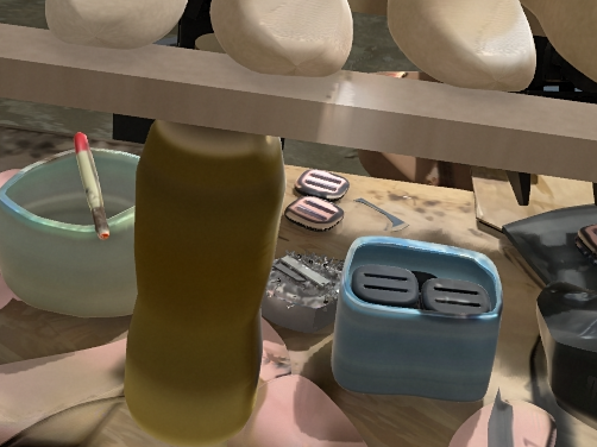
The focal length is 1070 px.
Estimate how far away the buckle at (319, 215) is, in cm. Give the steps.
Real size ~ 4.5 cm
Edge pixels: (289, 205), (338, 222)
Apparent size = sqrt((338 - 289)**2 + (222 - 205)**2) = 52 px
Distance = focal length * real size / apparent size = 1070 * 4.5 / 52 = 92.6 cm
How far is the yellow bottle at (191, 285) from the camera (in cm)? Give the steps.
Real size ~ 7.4 cm
Edge pixels: (136, 278), (263, 296)
Apparent size = sqrt((263 - 136)**2 + (296 - 278)**2) = 128 px
Distance = focal length * real size / apparent size = 1070 * 7.4 / 128 = 61.9 cm
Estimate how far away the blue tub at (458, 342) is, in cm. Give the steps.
Real size ~ 10.3 cm
Edge pixels: (336, 310), (499, 330)
Apparent size = sqrt((499 - 336)**2 + (330 - 310)**2) = 164 px
Distance = focal length * real size / apparent size = 1070 * 10.3 / 164 = 67.2 cm
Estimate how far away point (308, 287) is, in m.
0.770
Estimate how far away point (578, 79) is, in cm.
76.1
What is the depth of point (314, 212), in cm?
89.8
